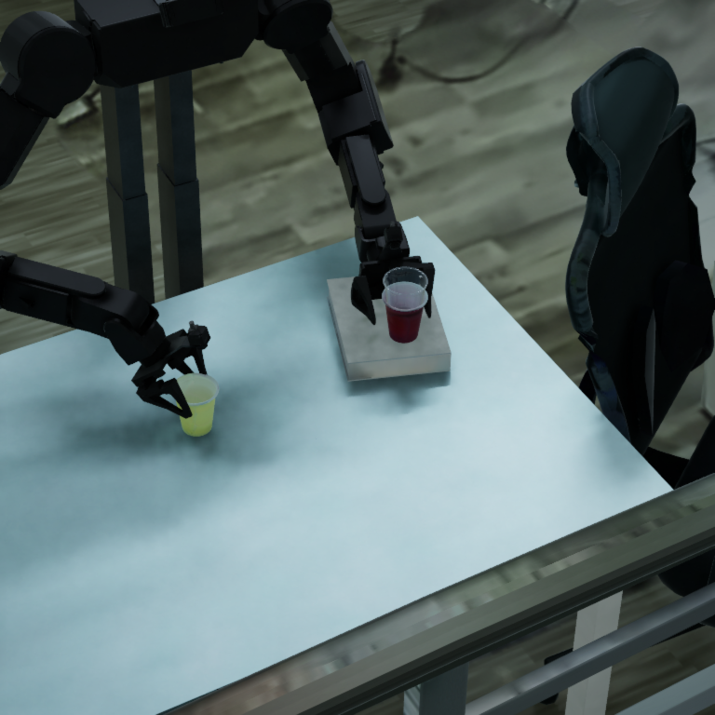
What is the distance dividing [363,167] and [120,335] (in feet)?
1.89

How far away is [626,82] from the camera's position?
3213 mm

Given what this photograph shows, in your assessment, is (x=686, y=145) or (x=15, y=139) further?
(x=686, y=145)

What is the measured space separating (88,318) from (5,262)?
0.498 ft

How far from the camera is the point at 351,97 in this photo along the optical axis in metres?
3.48

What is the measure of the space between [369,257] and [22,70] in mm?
669

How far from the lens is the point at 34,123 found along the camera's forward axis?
3.05 meters

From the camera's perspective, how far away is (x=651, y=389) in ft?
10.98

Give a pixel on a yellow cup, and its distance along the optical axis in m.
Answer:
(198, 388), 3.181 m

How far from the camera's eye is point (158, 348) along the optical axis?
3.09 m

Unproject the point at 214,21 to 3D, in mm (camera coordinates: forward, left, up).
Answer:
(3107, 219, 515)

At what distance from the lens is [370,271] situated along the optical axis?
3.31 meters

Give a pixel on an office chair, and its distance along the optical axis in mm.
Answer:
[656, 303], 3438 mm

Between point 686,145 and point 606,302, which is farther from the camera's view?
point 686,145

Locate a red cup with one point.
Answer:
[401, 333]

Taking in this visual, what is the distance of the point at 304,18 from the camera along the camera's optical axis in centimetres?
317.1

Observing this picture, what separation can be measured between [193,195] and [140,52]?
43.0 cm

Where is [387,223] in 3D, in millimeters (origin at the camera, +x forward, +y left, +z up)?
(3355, -50, 221)

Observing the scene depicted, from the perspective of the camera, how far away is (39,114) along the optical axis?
3.05m

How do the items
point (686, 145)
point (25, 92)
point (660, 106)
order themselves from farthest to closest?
point (686, 145), point (660, 106), point (25, 92)

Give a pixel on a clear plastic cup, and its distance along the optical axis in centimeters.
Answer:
(399, 277), 327.2 centimeters
